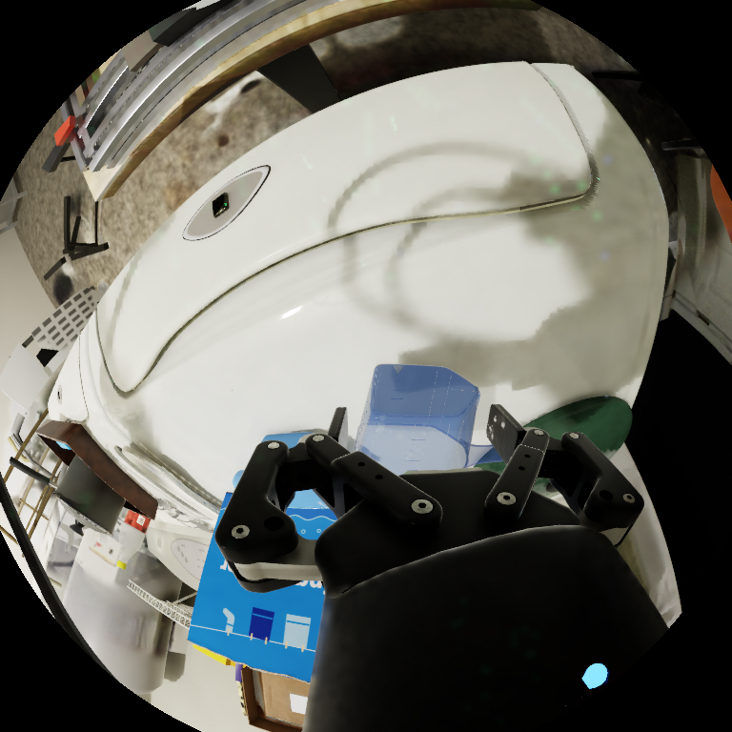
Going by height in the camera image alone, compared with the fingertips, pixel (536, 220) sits higher.
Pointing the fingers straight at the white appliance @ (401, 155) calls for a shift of 11 millimeters left and 160 millimeters up.
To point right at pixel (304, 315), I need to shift 72 millimeters left and 58 millimeters up.
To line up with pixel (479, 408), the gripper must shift right.
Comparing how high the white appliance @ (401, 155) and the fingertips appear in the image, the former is higher.
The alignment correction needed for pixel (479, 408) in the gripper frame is 60 millimeters right and 19 millimeters down.
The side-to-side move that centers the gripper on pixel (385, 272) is 21 millimeters left.
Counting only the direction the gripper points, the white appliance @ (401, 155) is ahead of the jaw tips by 8 millimeters.
